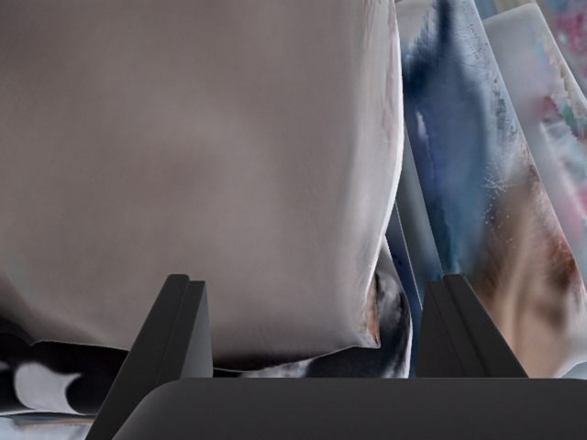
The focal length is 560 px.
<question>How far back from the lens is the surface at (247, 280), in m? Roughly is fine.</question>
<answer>around 0.18 m</answer>
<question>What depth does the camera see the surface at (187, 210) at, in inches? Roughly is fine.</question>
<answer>around 8 in</answer>
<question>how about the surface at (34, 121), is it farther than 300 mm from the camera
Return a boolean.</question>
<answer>false</answer>
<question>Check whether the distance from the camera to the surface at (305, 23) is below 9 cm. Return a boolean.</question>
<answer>false</answer>
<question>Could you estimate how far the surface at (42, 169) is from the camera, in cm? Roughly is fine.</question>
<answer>around 23 cm</answer>
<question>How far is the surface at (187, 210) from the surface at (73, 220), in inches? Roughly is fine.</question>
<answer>around 2 in</answer>
